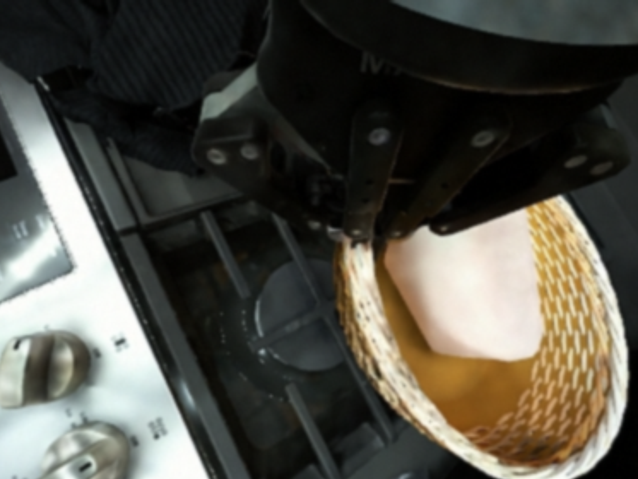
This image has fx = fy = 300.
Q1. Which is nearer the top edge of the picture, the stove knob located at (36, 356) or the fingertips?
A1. The fingertips

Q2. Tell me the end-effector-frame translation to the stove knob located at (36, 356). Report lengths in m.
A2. Left: 0.206 m, down: 0.057 m, forward: 0.050 m

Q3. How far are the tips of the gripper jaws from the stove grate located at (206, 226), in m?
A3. 0.144 m

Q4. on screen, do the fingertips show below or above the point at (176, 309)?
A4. Above

